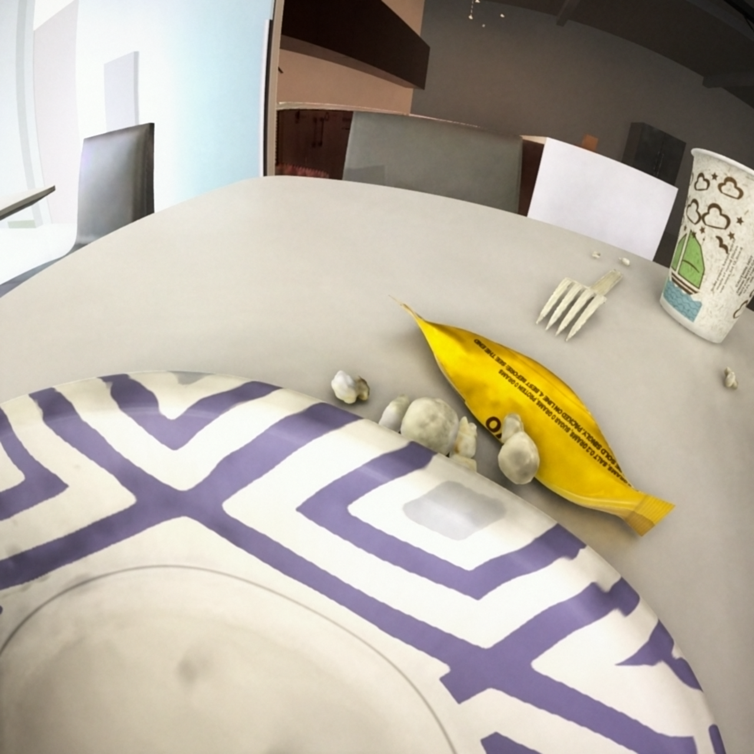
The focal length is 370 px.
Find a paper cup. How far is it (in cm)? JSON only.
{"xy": [713, 306], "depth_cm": 16.4}
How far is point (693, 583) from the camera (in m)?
0.064
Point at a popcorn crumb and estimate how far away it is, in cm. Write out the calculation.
Pixel: (341, 383)
Edge pixels: (331, 382), (369, 394)
Span in the image = √((369 − 331)² + (394 − 382)²) = 40 px
Physical span ≈ 1.1 cm
Distance = focal length × physical span / span in the image = 370 × 1.1 / 40 = 10.2 cm
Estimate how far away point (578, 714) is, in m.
0.028
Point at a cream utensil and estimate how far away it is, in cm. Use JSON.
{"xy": [601, 287], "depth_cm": 19.9}
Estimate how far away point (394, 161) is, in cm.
72.0
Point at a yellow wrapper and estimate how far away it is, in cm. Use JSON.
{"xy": [483, 384], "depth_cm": 10.6}
